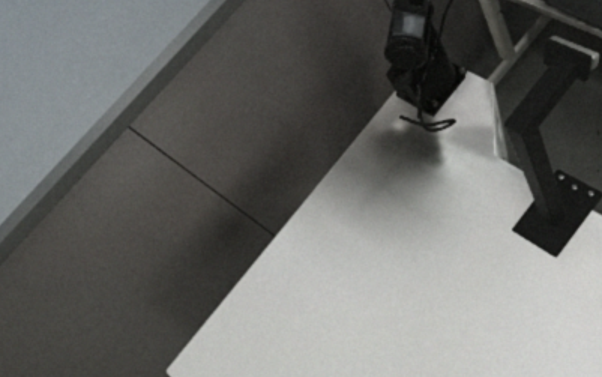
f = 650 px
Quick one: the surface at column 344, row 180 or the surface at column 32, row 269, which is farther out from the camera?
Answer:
The surface at column 32, row 269.
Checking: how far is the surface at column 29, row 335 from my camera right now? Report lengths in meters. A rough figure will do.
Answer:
1.4 meters.
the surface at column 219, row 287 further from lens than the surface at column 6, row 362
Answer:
Yes.
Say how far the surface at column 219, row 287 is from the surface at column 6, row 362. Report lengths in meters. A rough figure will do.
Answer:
0.5 meters.
